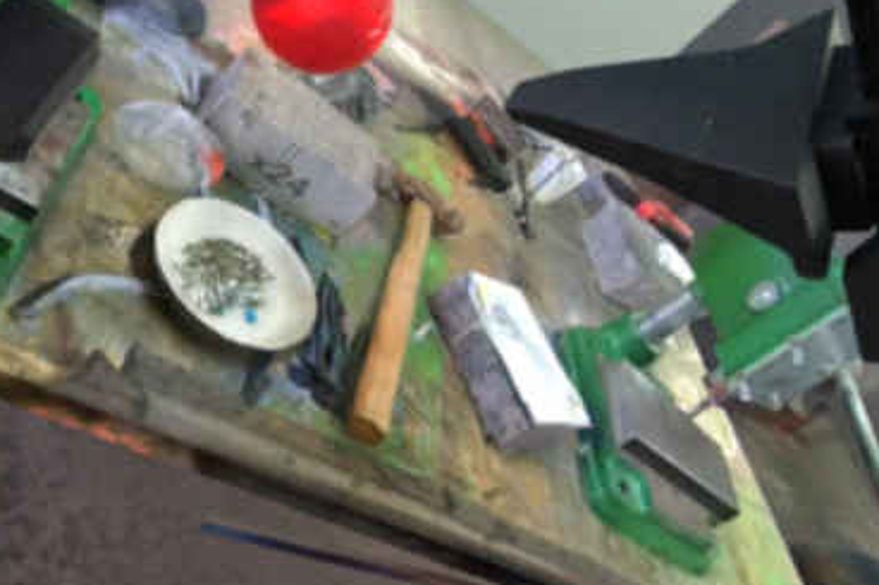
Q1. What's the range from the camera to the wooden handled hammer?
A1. Around 55.8 cm

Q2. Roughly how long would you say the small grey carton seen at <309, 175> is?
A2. Around 15.4 cm

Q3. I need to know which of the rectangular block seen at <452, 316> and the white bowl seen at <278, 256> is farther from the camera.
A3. The rectangular block

